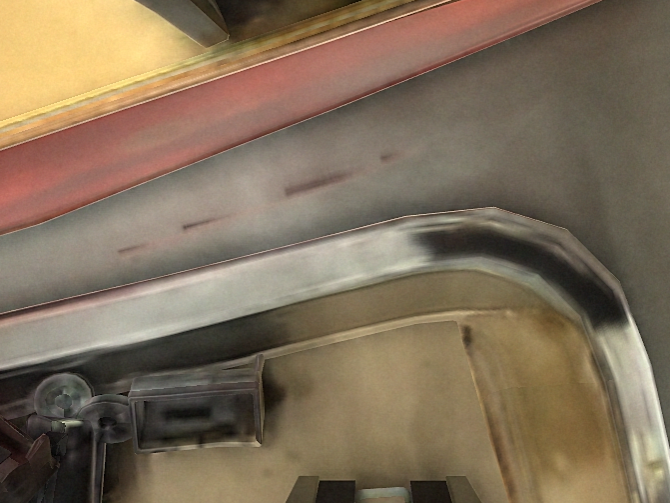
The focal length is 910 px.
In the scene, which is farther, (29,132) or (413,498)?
(413,498)

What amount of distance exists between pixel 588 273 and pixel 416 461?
0.188 ft

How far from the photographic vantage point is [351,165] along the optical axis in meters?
0.200

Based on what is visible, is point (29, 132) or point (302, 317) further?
point (302, 317)

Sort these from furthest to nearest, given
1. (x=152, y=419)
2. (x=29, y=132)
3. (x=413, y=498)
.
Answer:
(x=152, y=419) → (x=413, y=498) → (x=29, y=132)

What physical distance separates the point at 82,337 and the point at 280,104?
0.062 meters

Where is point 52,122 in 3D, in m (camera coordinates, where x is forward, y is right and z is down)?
(0.134, -0.041, -0.019)

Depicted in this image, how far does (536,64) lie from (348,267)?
2.43 inches

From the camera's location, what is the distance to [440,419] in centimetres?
19.9

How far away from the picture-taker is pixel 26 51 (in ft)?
0.459

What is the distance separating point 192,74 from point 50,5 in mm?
25

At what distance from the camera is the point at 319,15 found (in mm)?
136

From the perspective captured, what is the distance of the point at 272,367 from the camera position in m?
0.201

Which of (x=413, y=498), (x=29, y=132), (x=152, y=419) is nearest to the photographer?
(x=29, y=132)

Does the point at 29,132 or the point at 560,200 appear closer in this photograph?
the point at 29,132

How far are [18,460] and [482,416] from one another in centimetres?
9.5

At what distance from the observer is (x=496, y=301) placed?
18.8 centimetres

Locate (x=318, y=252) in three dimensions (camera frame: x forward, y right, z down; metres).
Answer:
(0.181, -0.003, 0.000)

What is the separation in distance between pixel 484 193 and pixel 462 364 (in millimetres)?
38

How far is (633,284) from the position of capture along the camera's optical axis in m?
0.199

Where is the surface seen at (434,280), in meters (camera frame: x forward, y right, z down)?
(0.185, 0.020, 0.006)

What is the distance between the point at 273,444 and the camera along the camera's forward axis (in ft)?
0.665

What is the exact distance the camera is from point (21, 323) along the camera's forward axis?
0.611ft
